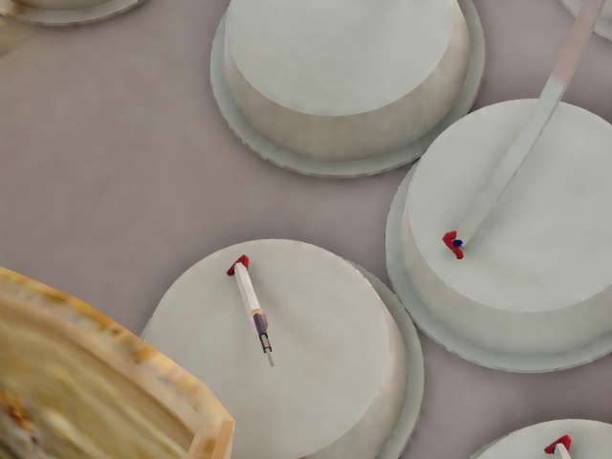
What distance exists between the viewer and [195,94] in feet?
1.85

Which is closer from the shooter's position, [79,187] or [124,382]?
[124,382]

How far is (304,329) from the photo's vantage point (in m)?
0.51

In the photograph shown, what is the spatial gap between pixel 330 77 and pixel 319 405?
0.09m

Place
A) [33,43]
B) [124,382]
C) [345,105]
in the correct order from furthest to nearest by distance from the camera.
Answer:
[33,43] > [345,105] > [124,382]

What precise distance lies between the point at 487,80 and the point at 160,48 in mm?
89

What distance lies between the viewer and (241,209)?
546mm

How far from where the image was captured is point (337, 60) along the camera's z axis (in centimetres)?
54.0

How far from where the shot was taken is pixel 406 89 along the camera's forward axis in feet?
1.75

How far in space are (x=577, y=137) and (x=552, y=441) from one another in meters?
0.08

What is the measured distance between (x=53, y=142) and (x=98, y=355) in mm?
211

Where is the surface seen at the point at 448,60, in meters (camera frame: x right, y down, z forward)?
(0.036, -0.043, 0.541)

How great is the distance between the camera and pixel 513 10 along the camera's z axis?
0.56 meters

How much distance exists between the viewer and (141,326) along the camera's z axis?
534 millimetres

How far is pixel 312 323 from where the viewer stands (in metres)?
0.51

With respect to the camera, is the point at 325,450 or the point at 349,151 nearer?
the point at 325,450

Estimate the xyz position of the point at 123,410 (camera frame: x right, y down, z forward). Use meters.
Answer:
(-0.031, 0.031, 0.365)
